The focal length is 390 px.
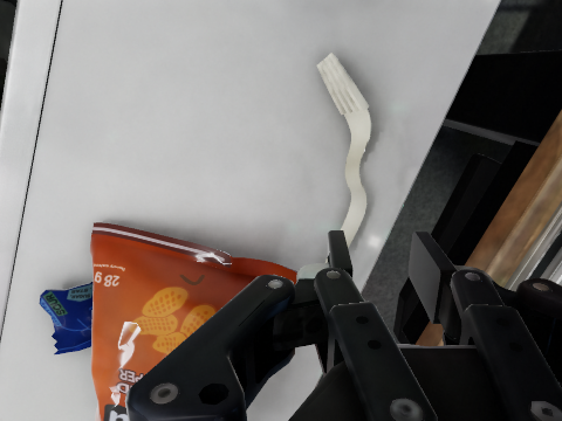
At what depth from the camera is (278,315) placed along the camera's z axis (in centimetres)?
11.5

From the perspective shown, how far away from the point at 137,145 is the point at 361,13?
136 millimetres

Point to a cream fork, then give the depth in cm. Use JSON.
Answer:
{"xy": [340, 94], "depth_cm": 20.3}

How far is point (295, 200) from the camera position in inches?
9.07

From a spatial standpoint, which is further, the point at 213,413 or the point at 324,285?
the point at 324,285

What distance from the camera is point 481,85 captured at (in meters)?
0.412

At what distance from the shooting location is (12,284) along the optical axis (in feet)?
0.769

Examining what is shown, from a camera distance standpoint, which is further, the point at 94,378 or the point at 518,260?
the point at 518,260

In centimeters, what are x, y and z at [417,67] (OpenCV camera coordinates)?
(7.4, -7.8, 21.0)

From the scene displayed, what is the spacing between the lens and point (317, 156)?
0.730ft

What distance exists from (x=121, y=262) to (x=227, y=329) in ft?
0.421

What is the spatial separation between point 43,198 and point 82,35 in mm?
88

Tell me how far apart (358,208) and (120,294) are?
0.450 ft

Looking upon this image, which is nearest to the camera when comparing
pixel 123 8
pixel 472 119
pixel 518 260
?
pixel 123 8

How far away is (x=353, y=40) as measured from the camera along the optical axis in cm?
20.3

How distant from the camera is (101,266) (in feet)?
0.687

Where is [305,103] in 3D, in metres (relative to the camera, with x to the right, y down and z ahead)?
(0.013, -0.058, 0.212)

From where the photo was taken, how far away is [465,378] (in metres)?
0.085
